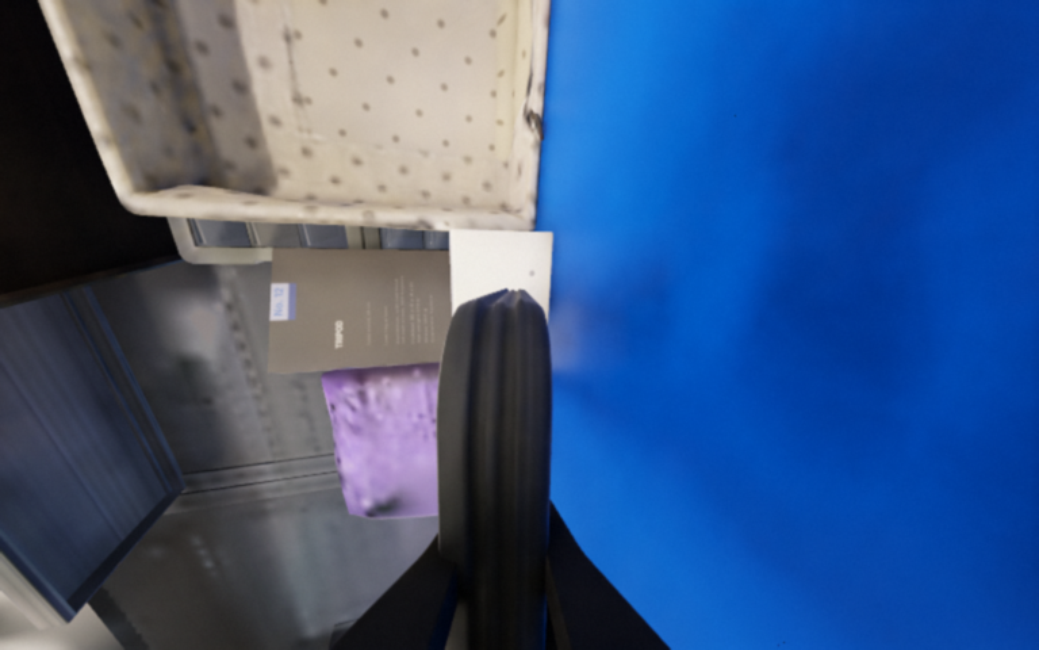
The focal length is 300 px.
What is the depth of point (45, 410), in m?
0.441
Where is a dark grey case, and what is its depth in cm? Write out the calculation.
Pixel: (502, 337)
Opposite edges: (437, 469), (550, 469)
Span in the image = 550 - 437 = 113 px
Actual span ≈ 2.1 cm
Depth = focal length * actual span / span in the image = 300 * 2.1 / 113 = 5.6 cm
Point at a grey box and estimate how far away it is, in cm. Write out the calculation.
Pixel: (398, 295)
Opposite edges: (359, 249), (359, 367)
Span in the image = 367 - 249 = 118 px
Actual span ≈ 13.6 cm
Depth = focal length * actual span / span in the image = 300 * 13.6 / 118 = 34.6 cm
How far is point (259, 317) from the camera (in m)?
0.555
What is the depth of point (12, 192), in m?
0.260
